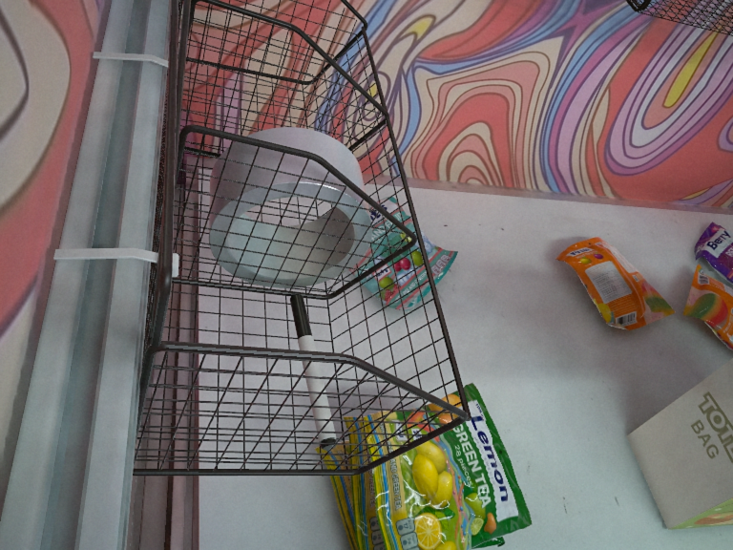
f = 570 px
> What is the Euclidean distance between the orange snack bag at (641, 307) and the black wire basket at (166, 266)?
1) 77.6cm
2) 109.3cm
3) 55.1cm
1) 77.6cm
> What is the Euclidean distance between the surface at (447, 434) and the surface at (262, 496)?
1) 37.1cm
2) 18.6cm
2) 18.6cm
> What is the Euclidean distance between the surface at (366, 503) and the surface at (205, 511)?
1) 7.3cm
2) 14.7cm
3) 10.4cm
2) 14.7cm
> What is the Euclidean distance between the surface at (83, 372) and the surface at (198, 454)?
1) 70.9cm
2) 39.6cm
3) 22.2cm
2) 39.6cm
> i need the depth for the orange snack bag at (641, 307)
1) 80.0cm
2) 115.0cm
1) 80.0cm
